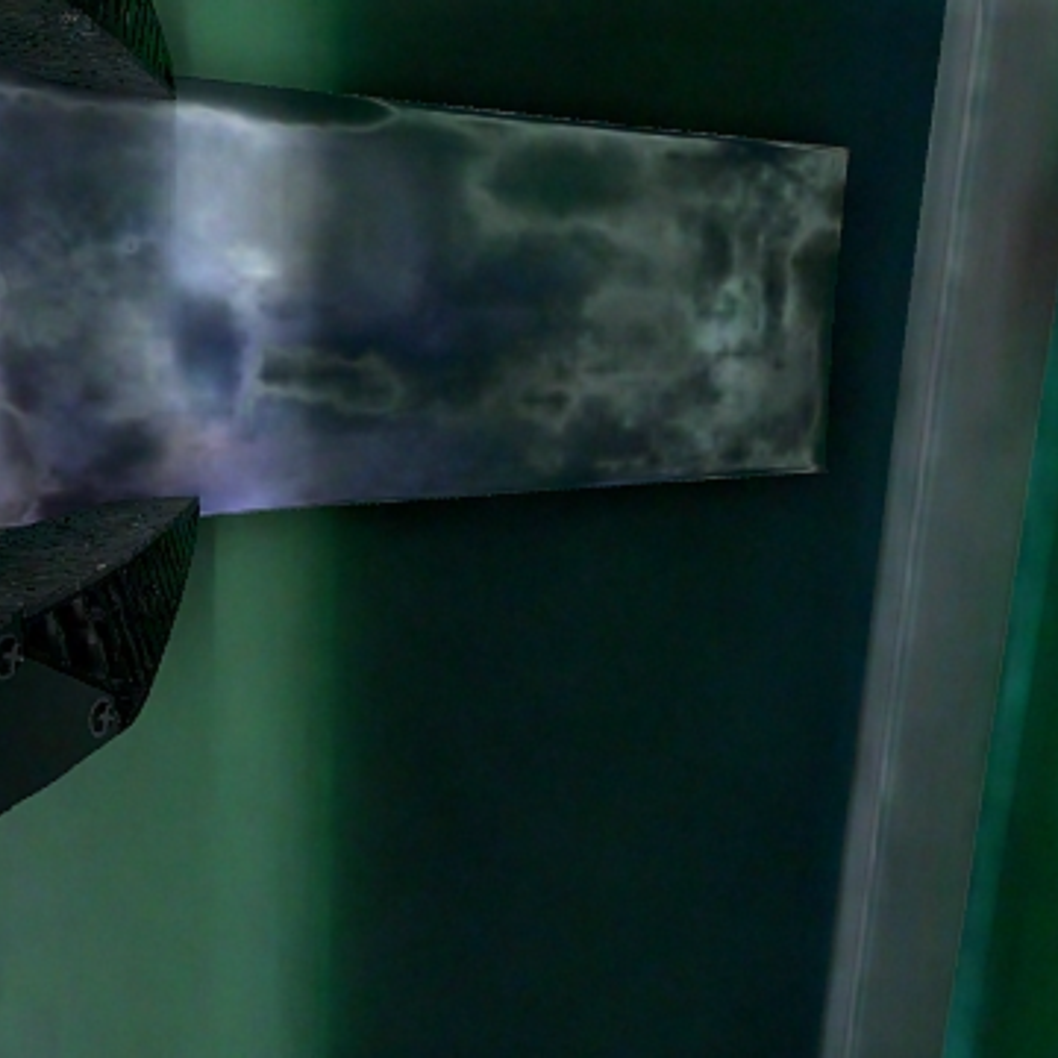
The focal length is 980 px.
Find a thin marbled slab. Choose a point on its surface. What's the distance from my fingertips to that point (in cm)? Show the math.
Where the fingertips would meet: pixel (183, 306), depth: about 18.9 cm
Thin marbled slab: pixel (274, 289), depth: about 18.5 cm
Forward = object depth - fingertip depth = 18.5 - 18.9 = -0.4 cm
Right of the fingertips: about 1.9 cm
Down from the fingertips: about -0.2 cm
Distance = sqrt(forward^2 + right^2 + down^2) = sqrt((-0.4)^2 + 1.9^2 + (-0.2)^2) = 2.0 cm
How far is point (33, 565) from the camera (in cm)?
14.1
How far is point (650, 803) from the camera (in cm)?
25.8
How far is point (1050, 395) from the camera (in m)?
0.291
